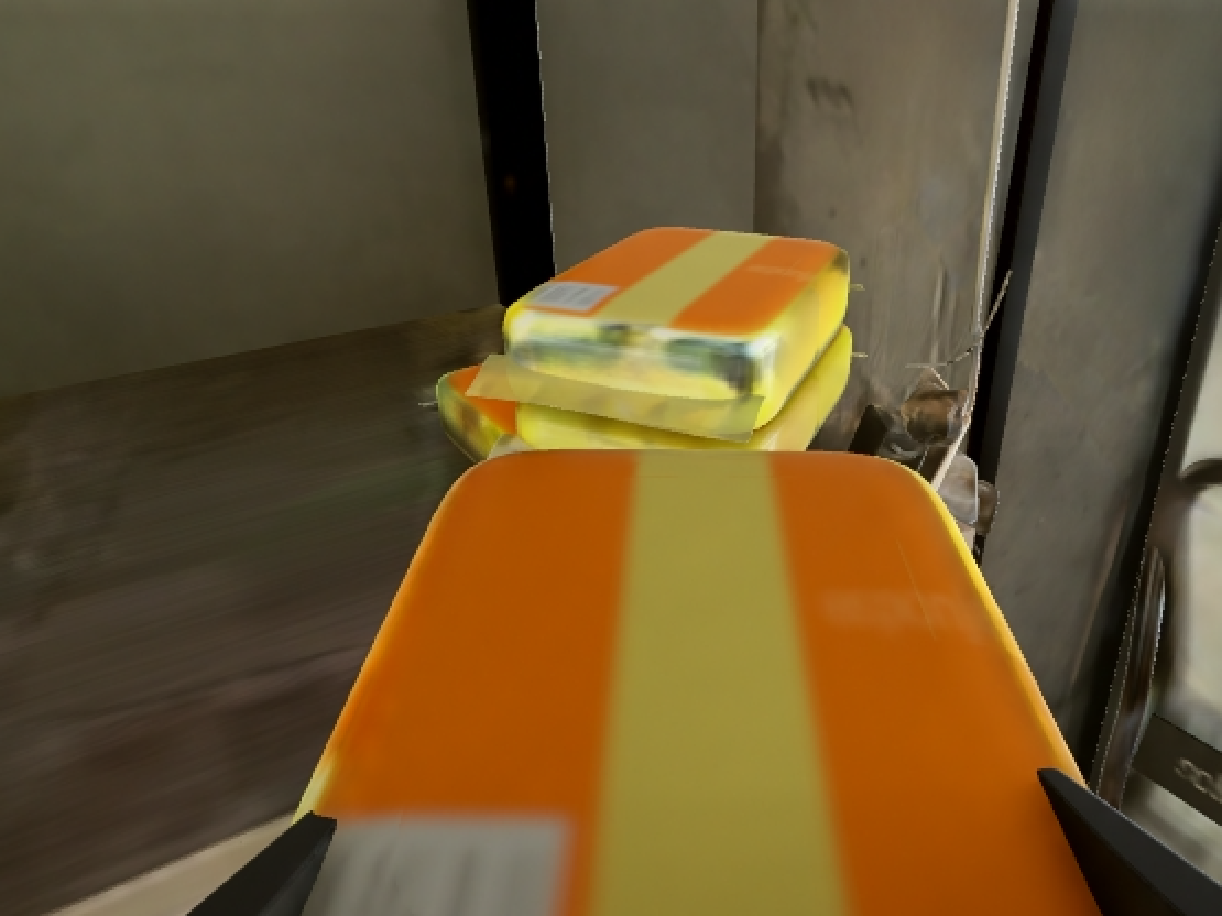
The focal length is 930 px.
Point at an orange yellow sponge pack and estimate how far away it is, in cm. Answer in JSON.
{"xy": [738, 344], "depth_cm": 23.3}
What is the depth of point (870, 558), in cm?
13.1
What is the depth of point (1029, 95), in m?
0.68
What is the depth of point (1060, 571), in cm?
100.9
